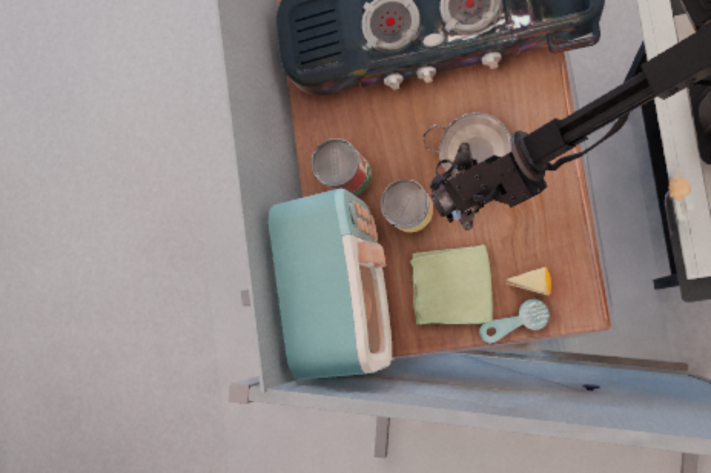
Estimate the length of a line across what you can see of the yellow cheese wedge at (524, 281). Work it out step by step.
Physical size ~ 5.9 cm
Endpoints: (505, 281), (551, 281)
Size in the image = 551 - 505 = 46 px
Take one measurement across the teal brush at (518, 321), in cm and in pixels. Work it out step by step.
Physical size ~ 9.4 cm
Endpoints: (483, 339), (546, 308)
Size in the image = sqrt((546 - 483)**2 + (339 - 308)**2) = 70 px
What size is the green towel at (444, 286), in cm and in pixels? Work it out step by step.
Physical size ~ 10.8 cm
Endpoints: (413, 289), (491, 283)
Size in the image = sqrt((491 - 413)**2 + (289 - 283)**2) = 78 px
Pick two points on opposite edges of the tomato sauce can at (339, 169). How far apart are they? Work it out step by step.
Physical size ~ 6.4 cm
Endpoints: (324, 185), (357, 152)
Size in the image = sqrt((357 - 324)**2 + (185 - 152)**2) = 47 px
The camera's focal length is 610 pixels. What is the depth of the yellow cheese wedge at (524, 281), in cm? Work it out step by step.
Depth = focal length * physical size / size in the image = 610 * 5.9 / 46 = 78.2 cm
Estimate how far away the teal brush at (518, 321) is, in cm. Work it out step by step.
Depth = focal length * physical size / size in the image = 610 * 9.4 / 70 = 81.9 cm
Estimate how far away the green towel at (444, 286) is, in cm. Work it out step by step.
Depth = focal length * physical size / size in the image = 610 * 10.8 / 78 = 84.5 cm
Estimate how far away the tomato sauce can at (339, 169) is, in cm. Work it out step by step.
Depth = focal length * physical size / size in the image = 610 * 6.4 / 47 = 83.1 cm
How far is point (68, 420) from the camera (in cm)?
173.2
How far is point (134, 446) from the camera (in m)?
1.69
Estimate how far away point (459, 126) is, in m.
0.85
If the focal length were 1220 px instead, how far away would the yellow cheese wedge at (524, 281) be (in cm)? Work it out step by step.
Depth = focal length * physical size / size in the image = 1220 * 5.9 / 46 = 156.5 cm
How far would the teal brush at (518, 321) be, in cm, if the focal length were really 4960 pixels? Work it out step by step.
Depth = focal length * physical size / size in the image = 4960 * 9.4 / 70 = 666.1 cm
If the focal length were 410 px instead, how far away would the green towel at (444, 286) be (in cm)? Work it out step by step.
Depth = focal length * physical size / size in the image = 410 * 10.8 / 78 = 56.8 cm
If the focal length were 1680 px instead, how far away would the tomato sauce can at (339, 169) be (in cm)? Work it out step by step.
Depth = focal length * physical size / size in the image = 1680 * 6.4 / 47 = 228.8 cm
